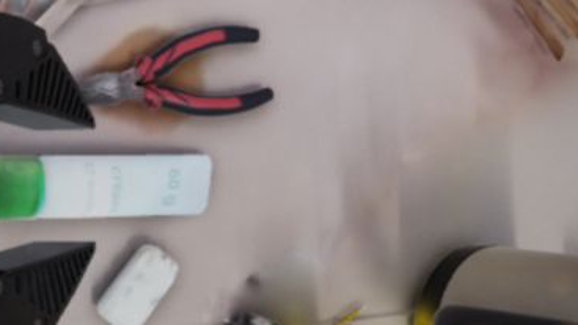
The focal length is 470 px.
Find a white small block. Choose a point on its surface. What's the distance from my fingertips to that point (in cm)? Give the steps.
Where the fingertips would meet: at (67, 185), depth ≈ 20.5 cm
White small block: at (126, 294), depth ≈ 27.1 cm
Forward = object depth - fingertip depth = 27.1 - 20.5 = 6.6 cm
Right of the fingertips ≈ 1.1 cm
Down from the fingertips ≈ 6.4 cm
Total distance = √(forward² + right² + down²) = √(6.6² + 1.1² + 6.4²) = 9.3 cm
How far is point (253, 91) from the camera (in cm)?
32.7
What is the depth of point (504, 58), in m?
0.491
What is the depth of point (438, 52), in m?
0.441
